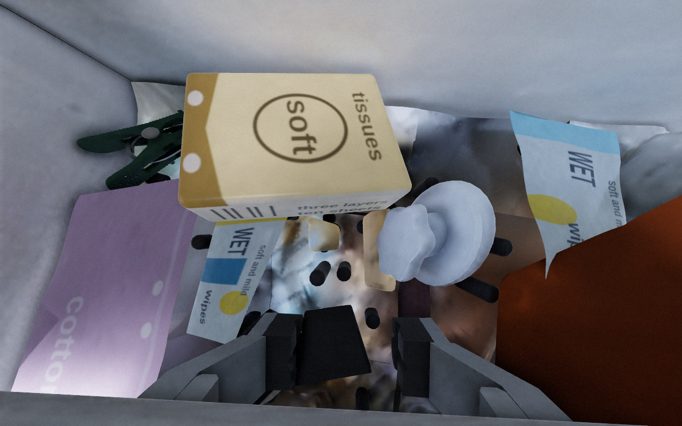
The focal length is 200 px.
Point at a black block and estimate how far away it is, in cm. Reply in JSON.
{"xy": [337, 354], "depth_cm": 7.1}
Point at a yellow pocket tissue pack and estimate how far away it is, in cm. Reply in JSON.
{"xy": [245, 174], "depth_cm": 6.3}
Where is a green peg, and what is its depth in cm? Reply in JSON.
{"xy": [170, 152], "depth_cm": 9.5}
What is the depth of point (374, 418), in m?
0.031
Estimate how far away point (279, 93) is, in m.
0.075
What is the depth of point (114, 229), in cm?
8.2
